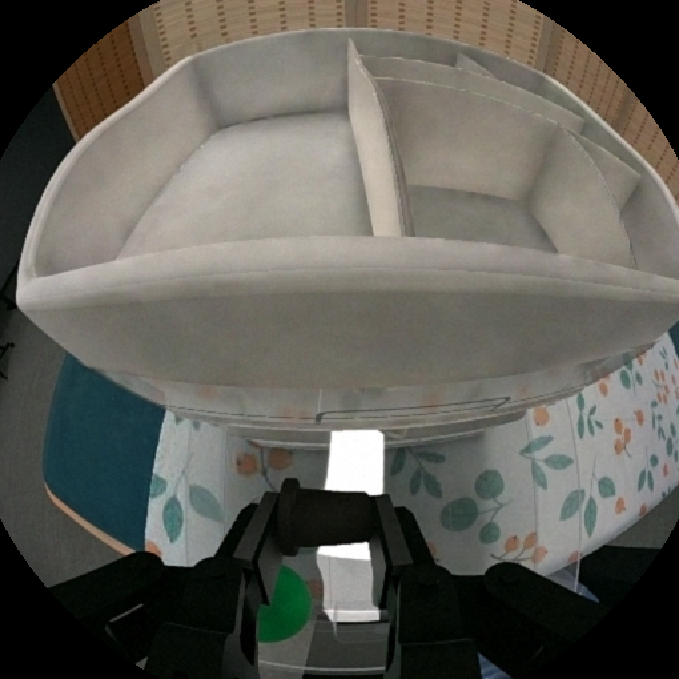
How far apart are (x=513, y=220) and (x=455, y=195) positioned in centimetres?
2.1

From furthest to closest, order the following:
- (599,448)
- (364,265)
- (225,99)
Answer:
(599,448) → (225,99) → (364,265)

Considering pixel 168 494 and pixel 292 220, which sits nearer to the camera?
pixel 292 220

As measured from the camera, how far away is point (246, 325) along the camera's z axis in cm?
3.2

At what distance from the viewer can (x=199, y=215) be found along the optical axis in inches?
2.74

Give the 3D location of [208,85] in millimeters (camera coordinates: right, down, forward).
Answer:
(-73, -141, 85)

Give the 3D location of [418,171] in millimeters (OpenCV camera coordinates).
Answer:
(23, -50, 65)

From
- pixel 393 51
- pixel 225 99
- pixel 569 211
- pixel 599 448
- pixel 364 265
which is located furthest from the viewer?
pixel 599 448

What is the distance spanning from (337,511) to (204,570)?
0.046 metres

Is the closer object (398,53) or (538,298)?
(538,298)

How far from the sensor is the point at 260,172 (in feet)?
0.261

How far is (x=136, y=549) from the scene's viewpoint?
0.154 meters

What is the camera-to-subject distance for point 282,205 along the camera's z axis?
6.9 centimetres

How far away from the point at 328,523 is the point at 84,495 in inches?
13.72

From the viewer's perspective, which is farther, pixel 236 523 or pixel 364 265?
pixel 236 523

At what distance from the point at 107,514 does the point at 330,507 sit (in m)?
0.309

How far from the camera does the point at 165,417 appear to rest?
22.4cm

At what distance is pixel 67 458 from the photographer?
0.190m

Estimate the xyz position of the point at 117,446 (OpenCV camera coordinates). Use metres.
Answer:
(-0.249, 0.120, 0.206)

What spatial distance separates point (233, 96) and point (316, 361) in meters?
0.162

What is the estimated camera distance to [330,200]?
0.228 feet

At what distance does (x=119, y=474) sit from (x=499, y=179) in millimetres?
377

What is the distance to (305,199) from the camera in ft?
0.230
